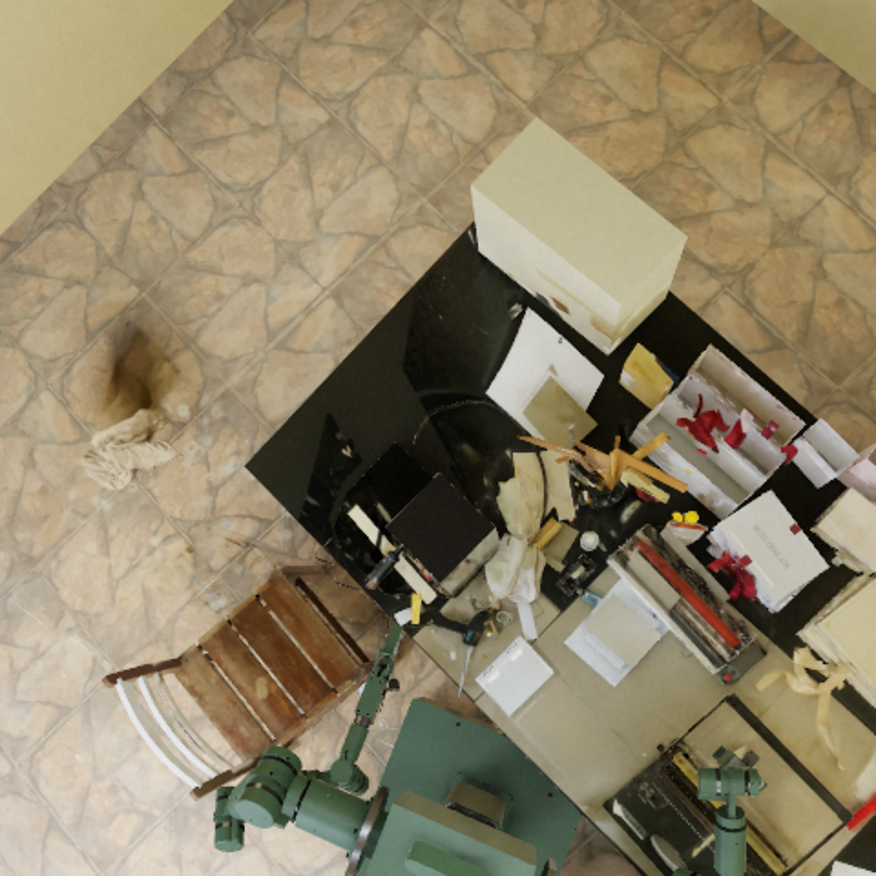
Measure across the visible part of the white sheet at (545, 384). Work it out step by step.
Actual span ≈ 28.7 cm
Endpoints: (509, 351), (593, 428)
Span in the image = √((593 − 509)² + (428 − 351)²) = 114 px
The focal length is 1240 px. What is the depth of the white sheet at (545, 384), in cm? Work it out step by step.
Depth = focal length × actual span / span in the image = 1240 × 28.7 / 114 = 312.2 cm
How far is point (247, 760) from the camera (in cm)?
345.1
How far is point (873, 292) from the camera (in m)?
3.79
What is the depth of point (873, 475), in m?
2.74
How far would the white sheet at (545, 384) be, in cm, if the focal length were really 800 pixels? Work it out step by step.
Depth = focal length × actual span / span in the image = 800 × 28.7 / 114 = 201.4 cm
